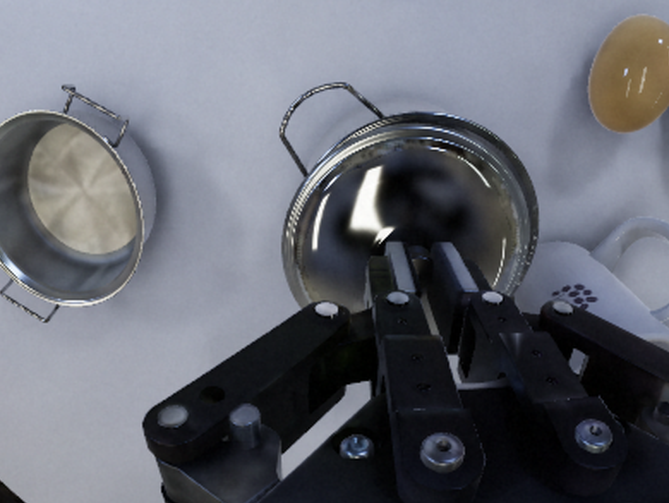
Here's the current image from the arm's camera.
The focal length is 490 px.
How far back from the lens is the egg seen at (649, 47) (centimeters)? 17.2
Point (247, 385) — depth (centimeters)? 9.2
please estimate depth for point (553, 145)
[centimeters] 23.2
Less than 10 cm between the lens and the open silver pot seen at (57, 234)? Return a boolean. false
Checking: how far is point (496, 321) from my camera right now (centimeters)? 11.4
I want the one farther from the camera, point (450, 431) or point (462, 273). point (462, 273)
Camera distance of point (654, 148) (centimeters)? 23.3
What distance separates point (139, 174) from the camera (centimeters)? 21.7
